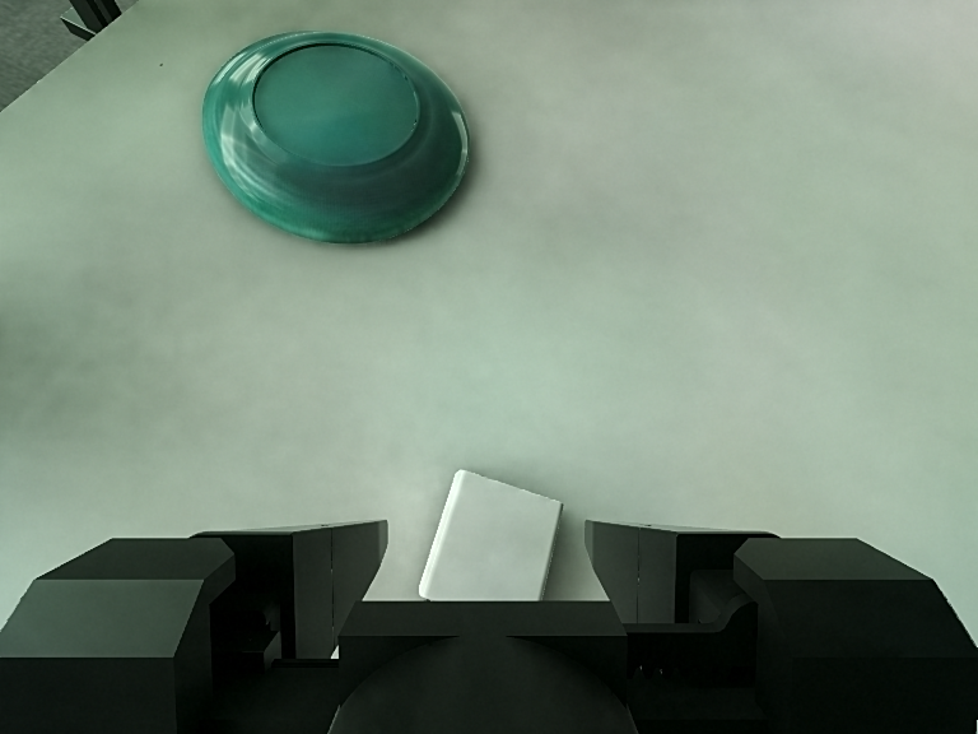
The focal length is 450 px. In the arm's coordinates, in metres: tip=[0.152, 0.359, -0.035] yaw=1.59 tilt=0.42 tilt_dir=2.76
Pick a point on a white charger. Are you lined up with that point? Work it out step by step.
White charger: at (490, 515)
Spot straight below the gripper: (471, 526)
Error right in the image ≈ 0.010 m
Error up in the image ≈ 0.005 m
Image right, in the arm's axes = (cos(yaw), sin(yaw)) = (cos(1.59), sin(1.59)) = (-0.019, 1.000)
Image up, in the arm's axes = (-sin(yaw), cos(yaw)) = (-1.000, -0.019)
Move = error right × image right + error up × image up = 0.010 × (-0.019, 1.000) + 0.005 × (-1.000, -0.019) = (-0.005, 0.010) m
Goal = tip + move = (0.152, 0.359) + (-0.005, 0.010) = (0.147, 0.369) m
Length of the move = √((-0.005)² + 0.010²) = 0.011 m
Lined up (within 0.02 m)? 0.011 < 0.02, so yes
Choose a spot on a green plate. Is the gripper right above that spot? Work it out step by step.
Green plate: at (297, 111)
Spot straight below the gripper: (471, 526)
Error right in the image ≈ -0.115 m
Error up in the image ≈ 0.246 m
Image right, in the arm's axes = (cos(yaw), sin(yaw)) = (cos(1.59), sin(1.59)) = (-0.019, 1.000)
Image up, in the arm's axes = (-sin(yaw), cos(yaw)) = (-1.000, -0.019)
Move = error right × image right + error up × image up = -0.115 × (-0.019, 1.000) + 0.246 × (-1.000, -0.019) = (-0.244, -0.120) m
Goal = tip + move = (0.152, 0.359) + (-0.244, -0.120) = (-0.092, 0.239) m
Length of the move = √((-0.244)² + (-0.120)²) = 0.272 m
Lined up (within 0.02 m)? 0.272 ≥ 0.02, so no
